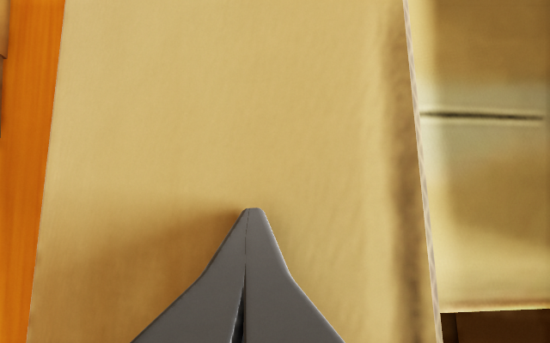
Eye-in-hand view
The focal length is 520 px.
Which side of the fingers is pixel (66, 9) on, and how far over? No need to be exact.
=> 0.08 m to the left
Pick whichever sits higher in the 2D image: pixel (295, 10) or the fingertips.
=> pixel (295, 10)
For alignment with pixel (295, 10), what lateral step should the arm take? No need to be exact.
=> 0.01 m to the right
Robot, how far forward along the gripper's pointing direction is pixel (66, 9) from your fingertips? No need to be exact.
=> approx. 0.11 m
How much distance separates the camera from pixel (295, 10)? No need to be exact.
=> approx. 0.13 m
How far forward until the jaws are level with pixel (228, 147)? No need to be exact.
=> approx. 0.02 m
